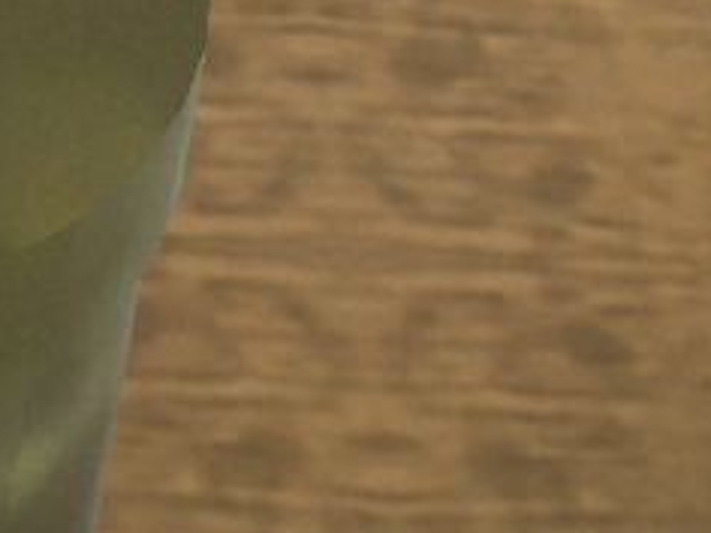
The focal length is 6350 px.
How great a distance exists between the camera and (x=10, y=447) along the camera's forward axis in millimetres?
398

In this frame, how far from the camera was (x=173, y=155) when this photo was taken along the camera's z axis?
0.399 metres

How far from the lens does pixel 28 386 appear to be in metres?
0.396

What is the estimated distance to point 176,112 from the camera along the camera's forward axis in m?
0.396

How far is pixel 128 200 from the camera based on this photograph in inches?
15.43
